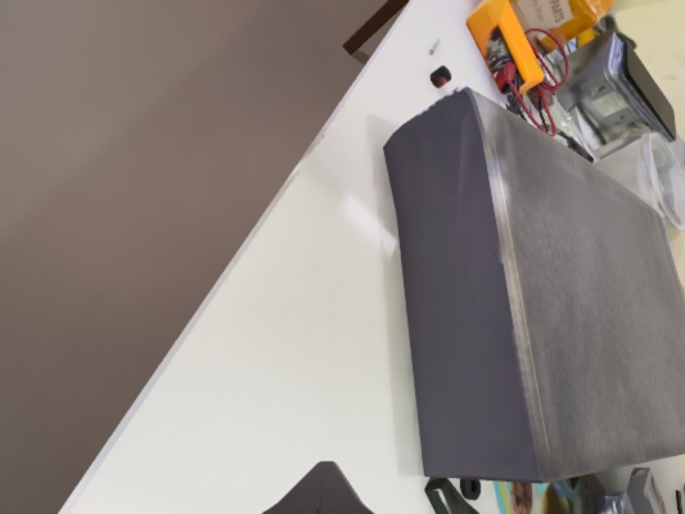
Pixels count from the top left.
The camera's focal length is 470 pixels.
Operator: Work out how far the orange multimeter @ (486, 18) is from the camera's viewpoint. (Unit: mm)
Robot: 567 mm
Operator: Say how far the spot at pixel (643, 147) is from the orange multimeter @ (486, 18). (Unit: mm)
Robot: 282 mm
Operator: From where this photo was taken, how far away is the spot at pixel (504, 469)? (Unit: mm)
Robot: 266 mm
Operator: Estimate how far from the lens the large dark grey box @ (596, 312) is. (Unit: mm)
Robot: 353 mm
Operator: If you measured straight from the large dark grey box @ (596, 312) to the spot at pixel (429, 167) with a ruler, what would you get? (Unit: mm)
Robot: 167 mm
